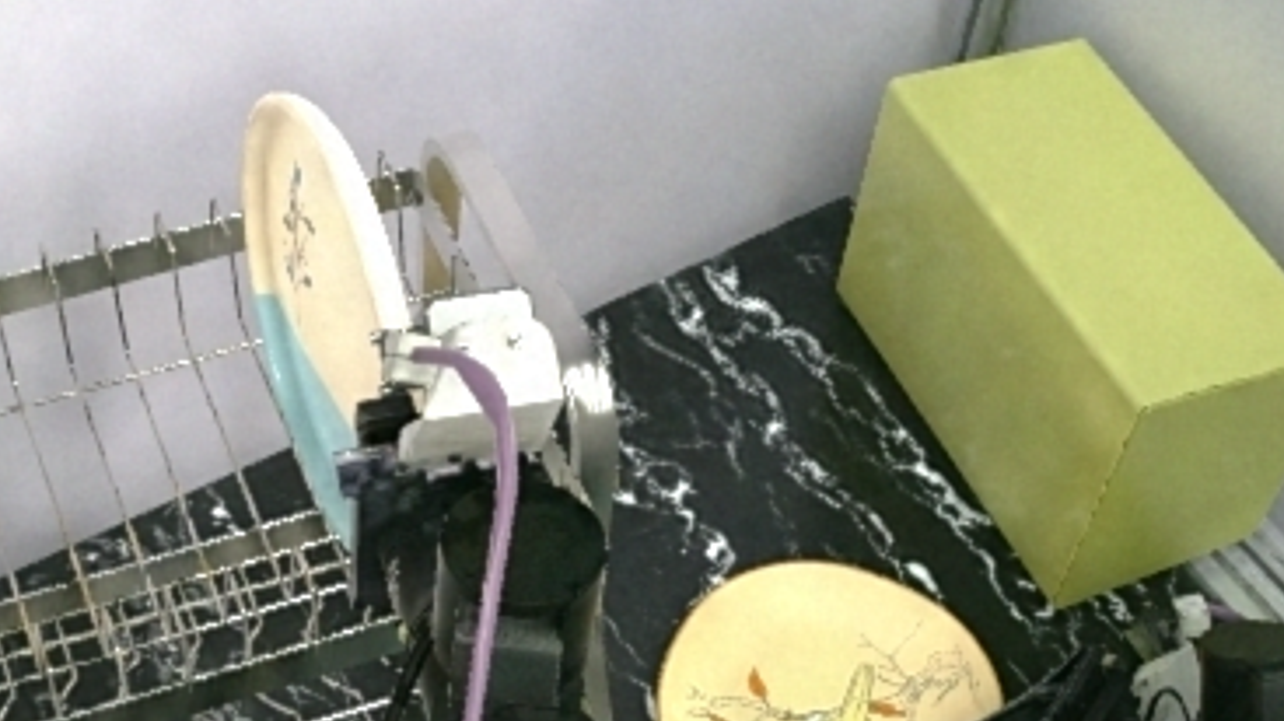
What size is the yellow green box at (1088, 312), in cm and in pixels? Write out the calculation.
Real size ≈ 35.2 cm
Endpoints: (923, 71), (1242, 538)
Apparent size = √((1242 - 923)² + (538 - 71)²) = 566 px
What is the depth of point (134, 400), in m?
1.440
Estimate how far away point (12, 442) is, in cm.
140.5
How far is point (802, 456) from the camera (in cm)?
152.2
